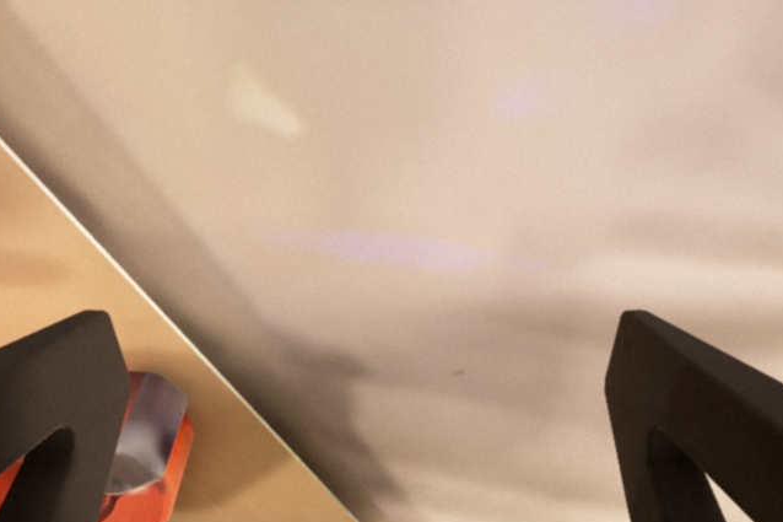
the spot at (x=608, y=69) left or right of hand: Right.
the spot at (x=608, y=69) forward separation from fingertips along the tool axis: 7 centimeters.
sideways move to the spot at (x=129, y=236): Left: 6 centimeters.
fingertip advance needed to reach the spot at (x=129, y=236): 7 centimeters.
